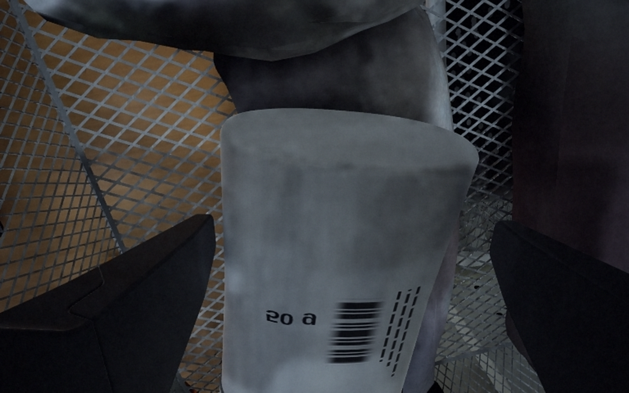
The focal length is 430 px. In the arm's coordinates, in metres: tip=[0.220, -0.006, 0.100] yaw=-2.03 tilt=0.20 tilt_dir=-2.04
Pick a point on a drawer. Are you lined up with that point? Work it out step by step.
Drawer: pixel (27, 35)
Going straight down, the gripper lands at: (339, 209)
Error right in the image ≈ -0.091 m
Error up in the image ≈ 0.044 m
Image right, in the arm's axes = (cos(yaw), sin(yaw)) = (cos(-2.03), sin(-2.03)) = (-0.443, -0.896)
Image up, in the arm's axes = (-sin(yaw), cos(yaw)) = (0.896, -0.443)
Move = error right × image right + error up × image up = -0.091 × (-0.443, -0.896) + 0.044 × (0.896, -0.443) = (0.080, 0.062) m
Goal = tip + move = (0.220, -0.006) + (0.080, 0.062) = (0.300, 0.056) m
Length of the move = √(0.080² + 0.062²) = 0.101 m
Lined up (within 0.02 m)? 0.101 ≥ 0.02, so no
